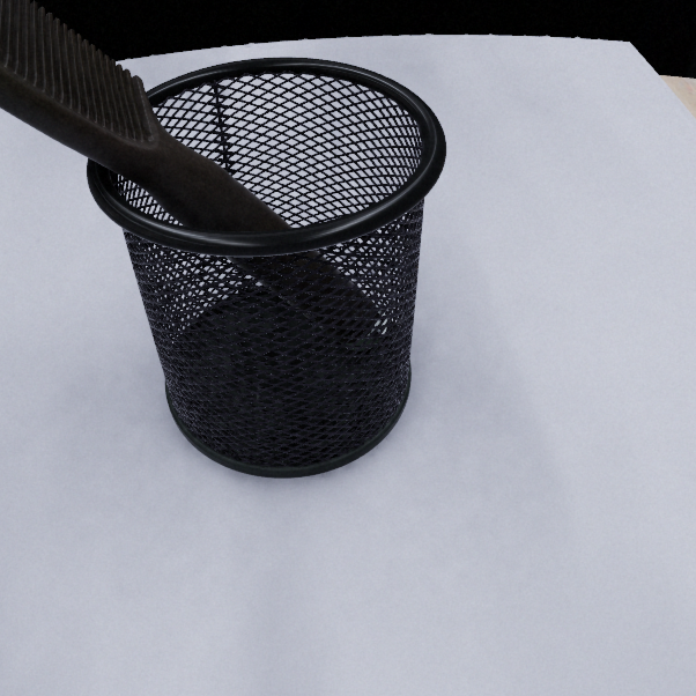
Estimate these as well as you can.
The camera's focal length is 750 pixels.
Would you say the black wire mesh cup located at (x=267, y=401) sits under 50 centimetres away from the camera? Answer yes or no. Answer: Yes
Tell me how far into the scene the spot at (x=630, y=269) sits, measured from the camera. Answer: The spot at (x=630, y=269) appears at a camera distance of 29.9 centimetres.
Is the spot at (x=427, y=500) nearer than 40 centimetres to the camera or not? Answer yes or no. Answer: Yes
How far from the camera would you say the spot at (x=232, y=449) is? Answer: Judging by eye, the spot at (x=232, y=449) is 22.4 centimetres from the camera.
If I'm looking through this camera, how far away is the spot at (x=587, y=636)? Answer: Along the camera's viewing axis, the spot at (x=587, y=636) is 19.5 centimetres out.
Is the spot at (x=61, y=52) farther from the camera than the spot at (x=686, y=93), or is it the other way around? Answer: Of the spot at (x=61, y=52) and the spot at (x=686, y=93), the more distant from the viewpoint is the spot at (x=686, y=93).
